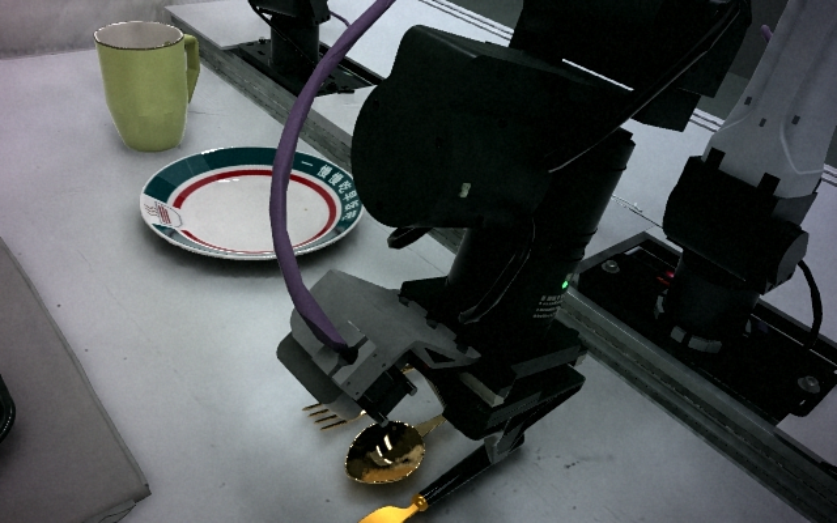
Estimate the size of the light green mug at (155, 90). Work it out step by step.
True span: about 13.4 cm
Endpoints: (142, 21), (167, 150)
Span in pixels = sqrt((167 - 142)^2 + (150 - 21)^2) = 131 px
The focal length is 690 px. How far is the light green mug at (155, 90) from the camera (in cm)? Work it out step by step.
Depth = focal length * true span / span in pixels = 690 * 13.4 / 131 = 70.6 cm
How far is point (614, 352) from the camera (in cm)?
56.7
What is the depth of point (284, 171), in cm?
25.6
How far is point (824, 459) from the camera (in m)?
0.448
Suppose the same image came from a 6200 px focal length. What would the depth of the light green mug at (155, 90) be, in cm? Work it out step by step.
Depth = focal length * true span / span in pixels = 6200 * 13.4 / 131 = 634.2 cm
